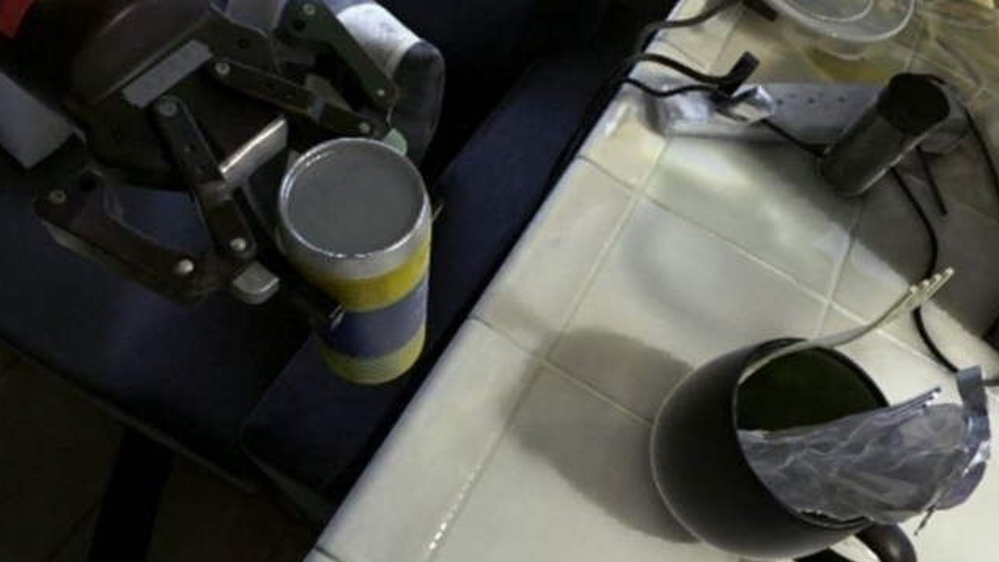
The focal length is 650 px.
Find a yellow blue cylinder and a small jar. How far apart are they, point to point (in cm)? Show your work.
Yellow blue cylinder: pixel (362, 210), depth ≈ 23.7 cm
Small jar: pixel (858, 158), depth ≈ 47.3 cm
Difference across the image ≈ 31.0 cm
Depth difference = 47.3 - 23.7 = 23.6 cm
Distance = √(difference across the image² + depth difference²) = √(31.0² + 23.6²) = 39.0 cm
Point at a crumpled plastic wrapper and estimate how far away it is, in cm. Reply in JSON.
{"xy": [840, 468], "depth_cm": 26.4}
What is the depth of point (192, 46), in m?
0.256
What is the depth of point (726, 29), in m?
0.575
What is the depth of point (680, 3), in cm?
57.7
